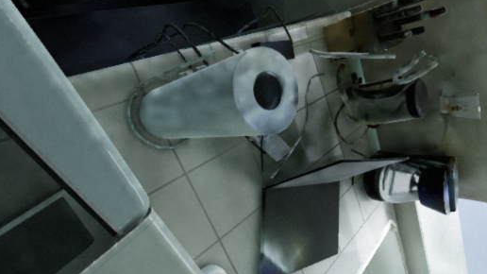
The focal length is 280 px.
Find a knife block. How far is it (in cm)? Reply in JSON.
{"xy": [371, 23], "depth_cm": 66.5}
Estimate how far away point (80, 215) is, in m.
0.250
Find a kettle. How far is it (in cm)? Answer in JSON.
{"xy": [397, 105], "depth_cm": 74.5}
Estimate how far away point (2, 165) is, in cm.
34.6
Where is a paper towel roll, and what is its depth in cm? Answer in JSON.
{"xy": [261, 104], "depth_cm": 31.7}
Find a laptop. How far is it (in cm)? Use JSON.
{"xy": [288, 221], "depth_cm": 66.7}
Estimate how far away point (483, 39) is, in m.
0.691
